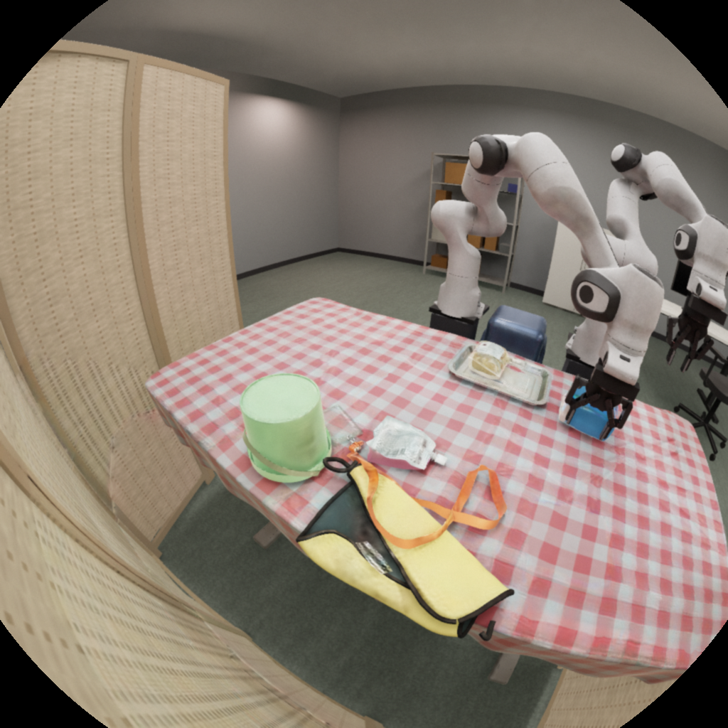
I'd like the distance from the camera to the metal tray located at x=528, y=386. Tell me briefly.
Around 678 mm.

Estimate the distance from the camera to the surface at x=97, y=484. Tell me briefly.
Roughly 619 mm from the viewpoint.

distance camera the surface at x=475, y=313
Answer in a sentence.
That's 1002 mm.

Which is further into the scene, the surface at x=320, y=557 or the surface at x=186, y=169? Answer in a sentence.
I'd go with the surface at x=186, y=169.

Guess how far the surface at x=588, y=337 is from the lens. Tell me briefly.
Somewhere near 756 mm.

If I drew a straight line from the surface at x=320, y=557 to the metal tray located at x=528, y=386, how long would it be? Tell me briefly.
roughly 607 mm

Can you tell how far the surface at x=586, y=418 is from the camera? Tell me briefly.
Estimated at 515 mm.

